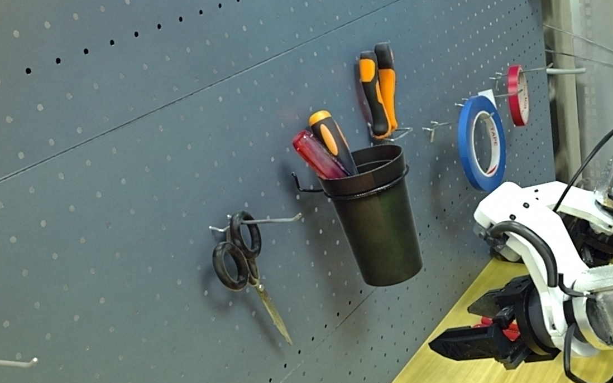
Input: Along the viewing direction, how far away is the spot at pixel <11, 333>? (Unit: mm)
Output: Roughly 520 millimeters.
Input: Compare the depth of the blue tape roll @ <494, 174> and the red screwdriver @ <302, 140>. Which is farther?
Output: The blue tape roll.
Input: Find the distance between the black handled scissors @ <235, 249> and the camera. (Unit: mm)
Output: Roughly 653 millimeters.
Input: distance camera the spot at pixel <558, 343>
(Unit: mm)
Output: Roughly 565 millimeters.
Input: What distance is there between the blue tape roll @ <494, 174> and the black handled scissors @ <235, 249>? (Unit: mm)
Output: Roughly 442 millimeters.
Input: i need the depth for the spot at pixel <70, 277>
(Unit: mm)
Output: Roughly 556 millimeters.
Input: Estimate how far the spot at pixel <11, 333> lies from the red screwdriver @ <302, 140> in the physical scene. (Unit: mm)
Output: Roughly 300 millimeters.
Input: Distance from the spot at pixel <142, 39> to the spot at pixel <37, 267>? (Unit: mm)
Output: Roughly 189 millimeters.
